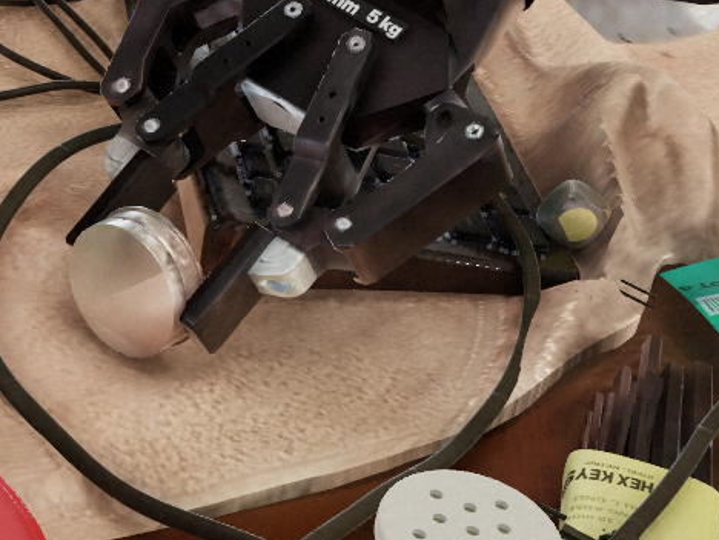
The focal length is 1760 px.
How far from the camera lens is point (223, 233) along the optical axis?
1.908 ft

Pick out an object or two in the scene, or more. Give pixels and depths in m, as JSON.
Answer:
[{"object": "colour die", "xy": [567, 217], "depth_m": 0.636}, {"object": "black usb cable", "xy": [2, 96], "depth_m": 0.651}]

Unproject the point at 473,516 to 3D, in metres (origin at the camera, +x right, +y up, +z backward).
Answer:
(0.023, -0.050, -0.356)

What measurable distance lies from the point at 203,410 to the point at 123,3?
0.946 feet

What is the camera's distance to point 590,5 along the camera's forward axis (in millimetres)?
608

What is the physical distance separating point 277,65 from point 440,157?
0.066 metres

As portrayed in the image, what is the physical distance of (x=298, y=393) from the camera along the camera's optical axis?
1.791 feet

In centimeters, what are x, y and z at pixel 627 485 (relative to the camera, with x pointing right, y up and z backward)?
(7.8, -6.3, -51.3)

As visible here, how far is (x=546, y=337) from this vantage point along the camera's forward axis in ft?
1.911

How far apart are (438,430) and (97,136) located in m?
0.157

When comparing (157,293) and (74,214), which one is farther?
(74,214)

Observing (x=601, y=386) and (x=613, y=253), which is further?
(x=613, y=253)

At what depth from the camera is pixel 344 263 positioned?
526mm

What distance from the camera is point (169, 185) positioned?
0.556 meters

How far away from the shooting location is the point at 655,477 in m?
0.518

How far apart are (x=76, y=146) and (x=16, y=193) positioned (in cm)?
3.3

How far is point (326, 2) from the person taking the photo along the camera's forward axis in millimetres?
551

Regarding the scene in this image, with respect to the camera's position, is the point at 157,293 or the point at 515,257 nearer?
the point at 157,293
